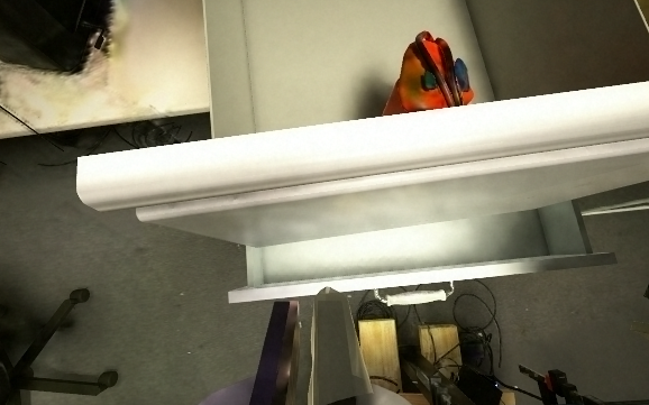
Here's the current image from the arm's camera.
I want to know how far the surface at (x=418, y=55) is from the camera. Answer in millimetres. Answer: 287
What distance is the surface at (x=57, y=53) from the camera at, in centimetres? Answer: 65.4
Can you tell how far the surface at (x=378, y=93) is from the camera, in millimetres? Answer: 429
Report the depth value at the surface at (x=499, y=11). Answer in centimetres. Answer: 39.5
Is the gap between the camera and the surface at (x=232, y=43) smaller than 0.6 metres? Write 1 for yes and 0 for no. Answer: 1
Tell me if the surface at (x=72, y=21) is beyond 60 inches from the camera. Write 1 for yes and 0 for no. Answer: 0
